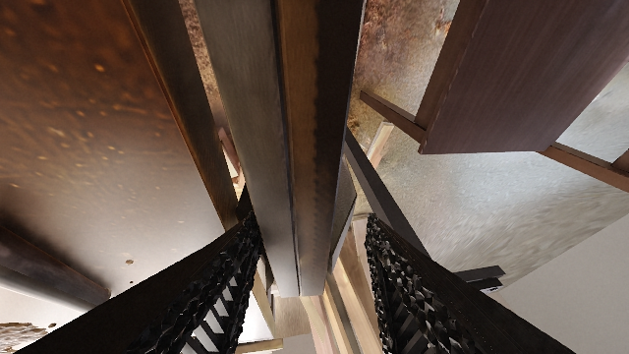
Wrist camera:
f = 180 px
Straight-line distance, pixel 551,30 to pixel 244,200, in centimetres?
~64.6 centimetres

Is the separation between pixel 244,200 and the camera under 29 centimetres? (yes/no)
Yes

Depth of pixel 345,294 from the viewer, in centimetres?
Maybe 132.7 centimetres.

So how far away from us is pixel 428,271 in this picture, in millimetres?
Approximately 53 millimetres.

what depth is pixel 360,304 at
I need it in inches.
Close to 50.2 inches.

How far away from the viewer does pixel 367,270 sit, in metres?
1.528 metres or so.

